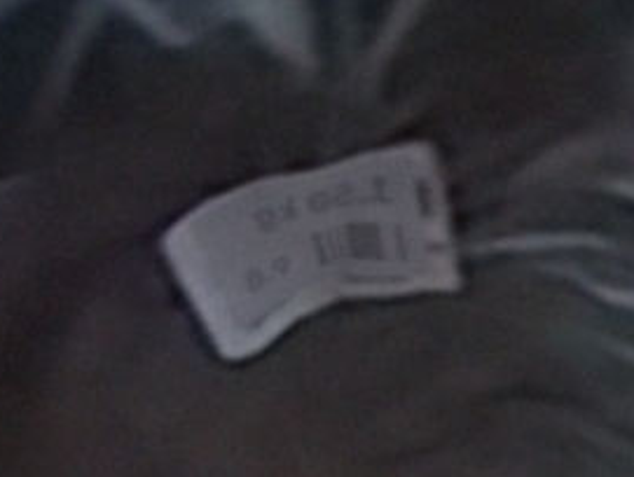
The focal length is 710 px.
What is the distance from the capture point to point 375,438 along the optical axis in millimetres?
136

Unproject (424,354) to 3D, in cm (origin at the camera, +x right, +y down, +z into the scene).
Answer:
(1.8, 2.0, 12.8)

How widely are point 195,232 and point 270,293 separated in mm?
19

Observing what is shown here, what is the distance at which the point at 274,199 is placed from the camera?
0.102 metres

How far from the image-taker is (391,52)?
0.274 ft

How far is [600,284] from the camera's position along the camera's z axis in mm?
110

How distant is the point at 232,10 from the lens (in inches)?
2.70

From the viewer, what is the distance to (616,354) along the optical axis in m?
0.117

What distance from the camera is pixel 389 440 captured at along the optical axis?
137 mm

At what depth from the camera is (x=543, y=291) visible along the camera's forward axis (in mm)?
114

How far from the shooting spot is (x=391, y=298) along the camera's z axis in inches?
4.69

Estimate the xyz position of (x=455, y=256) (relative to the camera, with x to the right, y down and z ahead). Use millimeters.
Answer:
(20, 3, 111)

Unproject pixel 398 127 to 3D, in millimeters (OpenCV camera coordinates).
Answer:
(10, -14, 96)
